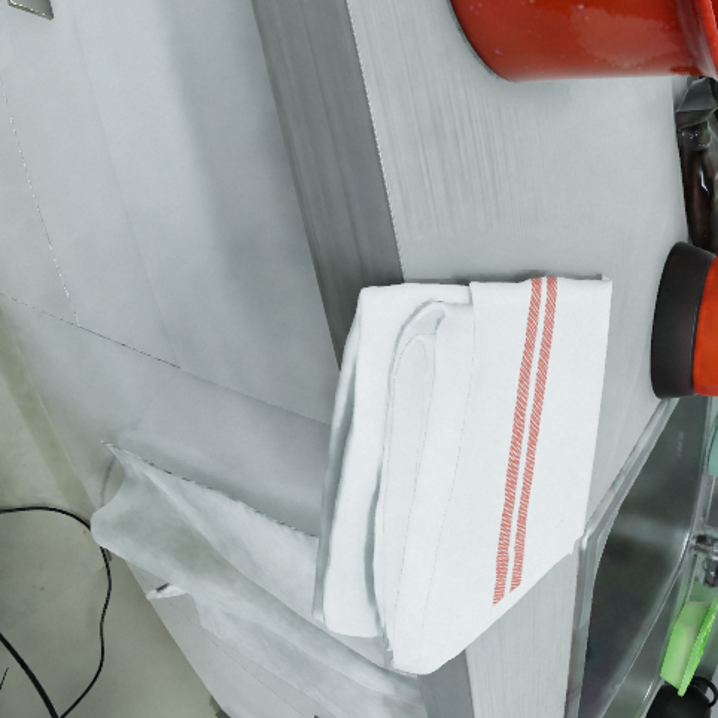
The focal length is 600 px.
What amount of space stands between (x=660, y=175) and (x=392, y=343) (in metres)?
0.28

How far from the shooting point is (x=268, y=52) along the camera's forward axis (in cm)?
16.1

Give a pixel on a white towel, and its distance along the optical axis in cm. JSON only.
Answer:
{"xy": [447, 486], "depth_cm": 19.7}

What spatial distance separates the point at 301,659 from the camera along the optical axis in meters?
0.48

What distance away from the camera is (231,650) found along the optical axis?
29.87 inches

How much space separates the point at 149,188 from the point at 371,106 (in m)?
0.20

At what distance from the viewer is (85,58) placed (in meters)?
0.29

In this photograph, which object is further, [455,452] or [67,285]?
[67,285]

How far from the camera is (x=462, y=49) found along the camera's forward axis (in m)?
0.17

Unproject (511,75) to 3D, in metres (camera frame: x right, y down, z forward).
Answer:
(0.052, -0.095, 0.183)

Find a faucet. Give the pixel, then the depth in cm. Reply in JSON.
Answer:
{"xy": [715, 545], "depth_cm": 72.7}

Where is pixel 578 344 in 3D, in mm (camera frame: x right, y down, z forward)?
(98, -6, 257)

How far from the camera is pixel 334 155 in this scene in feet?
0.54

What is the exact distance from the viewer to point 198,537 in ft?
1.69

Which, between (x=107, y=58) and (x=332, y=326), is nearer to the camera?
(x=332, y=326)

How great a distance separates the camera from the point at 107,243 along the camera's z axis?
1.261 feet

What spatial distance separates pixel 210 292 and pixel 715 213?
0.37 meters

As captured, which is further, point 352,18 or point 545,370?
point 545,370
